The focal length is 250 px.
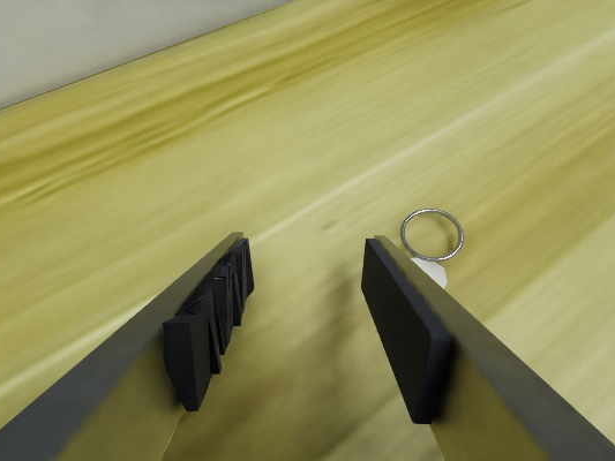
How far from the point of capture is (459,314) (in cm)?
4.3

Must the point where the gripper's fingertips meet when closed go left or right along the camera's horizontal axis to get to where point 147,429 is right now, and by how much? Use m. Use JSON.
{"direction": "left", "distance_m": 0.022}

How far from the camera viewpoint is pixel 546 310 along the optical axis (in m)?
0.109

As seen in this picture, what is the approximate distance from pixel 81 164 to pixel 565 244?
10.08 inches

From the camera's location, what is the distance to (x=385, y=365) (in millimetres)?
99

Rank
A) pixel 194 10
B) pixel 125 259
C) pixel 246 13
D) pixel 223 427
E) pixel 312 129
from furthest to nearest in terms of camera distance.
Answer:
pixel 246 13 > pixel 194 10 > pixel 312 129 > pixel 125 259 > pixel 223 427

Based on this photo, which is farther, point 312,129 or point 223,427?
point 312,129

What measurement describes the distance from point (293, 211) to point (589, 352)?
0.135 meters

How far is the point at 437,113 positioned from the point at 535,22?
135mm

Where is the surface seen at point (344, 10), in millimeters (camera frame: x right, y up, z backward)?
(29, 178, -203)

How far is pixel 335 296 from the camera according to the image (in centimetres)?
11.0

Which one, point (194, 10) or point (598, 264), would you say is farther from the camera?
point (194, 10)

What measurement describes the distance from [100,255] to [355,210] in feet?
0.414

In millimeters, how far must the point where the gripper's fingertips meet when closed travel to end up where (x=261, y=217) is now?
50

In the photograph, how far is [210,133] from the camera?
0.490 feet

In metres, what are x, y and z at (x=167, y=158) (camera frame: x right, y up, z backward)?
(-0.081, 0.041, -0.141)

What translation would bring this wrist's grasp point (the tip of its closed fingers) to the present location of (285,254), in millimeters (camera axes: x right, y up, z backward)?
(-11, 0, -32)

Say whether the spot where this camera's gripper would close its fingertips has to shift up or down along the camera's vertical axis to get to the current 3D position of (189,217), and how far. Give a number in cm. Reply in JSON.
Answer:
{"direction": "up", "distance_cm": 1.8}

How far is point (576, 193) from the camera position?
13.3cm

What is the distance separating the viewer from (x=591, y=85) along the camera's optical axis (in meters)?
0.166

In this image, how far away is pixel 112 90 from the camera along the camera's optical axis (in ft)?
0.541

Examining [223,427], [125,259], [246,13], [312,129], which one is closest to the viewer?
[223,427]

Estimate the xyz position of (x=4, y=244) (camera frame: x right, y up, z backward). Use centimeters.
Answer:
(-15.0, -0.7, -11.9)

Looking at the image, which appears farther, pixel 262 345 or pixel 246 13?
pixel 246 13

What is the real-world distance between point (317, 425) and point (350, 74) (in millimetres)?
197

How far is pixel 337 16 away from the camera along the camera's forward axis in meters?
0.200

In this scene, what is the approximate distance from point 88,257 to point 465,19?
11.84 inches
